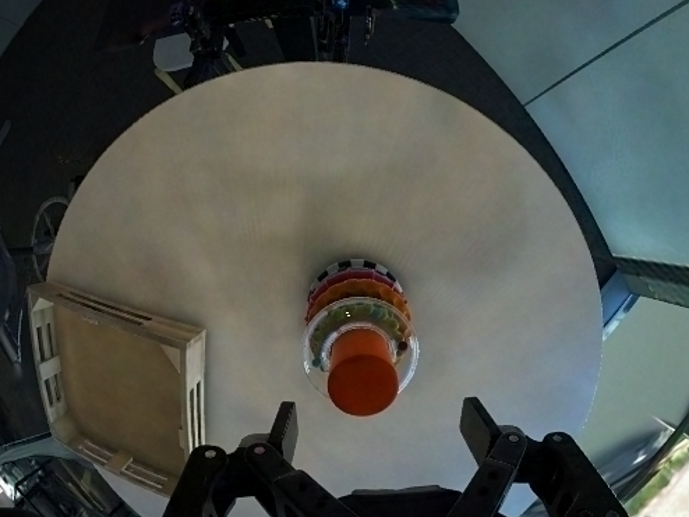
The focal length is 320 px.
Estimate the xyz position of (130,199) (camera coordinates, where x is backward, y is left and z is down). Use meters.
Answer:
(-0.349, 0.276, -0.076)

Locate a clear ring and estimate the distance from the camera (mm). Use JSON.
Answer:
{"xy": [315, 357], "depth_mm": 207}

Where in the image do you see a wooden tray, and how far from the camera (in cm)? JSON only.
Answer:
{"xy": [141, 409], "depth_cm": 37.4}

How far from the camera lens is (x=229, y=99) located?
1.102 ft

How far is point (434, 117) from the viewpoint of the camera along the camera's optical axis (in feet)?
1.102

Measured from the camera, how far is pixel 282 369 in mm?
367

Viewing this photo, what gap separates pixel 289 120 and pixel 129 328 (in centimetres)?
30.2

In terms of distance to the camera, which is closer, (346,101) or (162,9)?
(346,101)

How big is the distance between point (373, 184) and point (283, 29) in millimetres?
512

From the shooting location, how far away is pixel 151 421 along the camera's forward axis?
1.231 feet

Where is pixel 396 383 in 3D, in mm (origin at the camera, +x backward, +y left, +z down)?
(-166, -29, 69)

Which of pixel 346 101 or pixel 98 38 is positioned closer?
pixel 346 101

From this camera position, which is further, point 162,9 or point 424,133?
point 162,9

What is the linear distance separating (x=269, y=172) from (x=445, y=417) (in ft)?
1.222

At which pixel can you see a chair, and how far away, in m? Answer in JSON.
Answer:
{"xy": [7, 286], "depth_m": 0.698}

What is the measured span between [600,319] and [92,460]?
81.2 cm

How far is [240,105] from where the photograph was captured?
1.104 feet

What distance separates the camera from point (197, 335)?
1.113ft

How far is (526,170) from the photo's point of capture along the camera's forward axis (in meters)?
0.340

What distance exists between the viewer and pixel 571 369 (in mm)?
365
